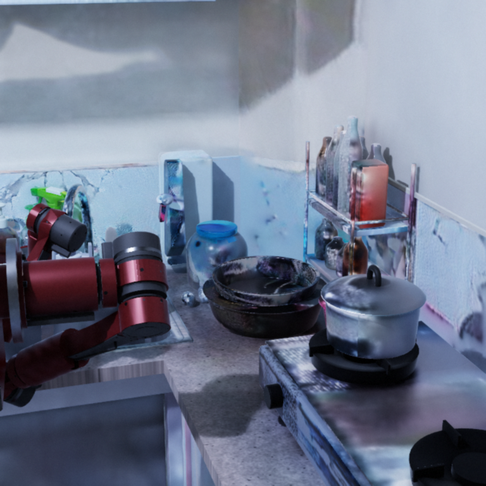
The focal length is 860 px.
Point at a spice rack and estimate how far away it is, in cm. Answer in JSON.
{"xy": [392, 223], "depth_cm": 202.5}
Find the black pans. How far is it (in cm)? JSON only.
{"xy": [284, 311], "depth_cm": 193.7}
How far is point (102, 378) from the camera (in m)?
1.852
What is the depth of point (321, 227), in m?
2.208
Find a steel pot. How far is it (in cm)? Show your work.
Location: (371, 311)
Opposite edges: (324, 300), (418, 324)
Span in the image = sqrt((418 - 324)^2 + (324 - 300)^2) = 97 px
True span ≈ 17.5 cm
Distance = focal length * true span / span in the image = 860 * 17.5 / 97 = 155.2 cm
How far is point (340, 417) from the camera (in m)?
1.438
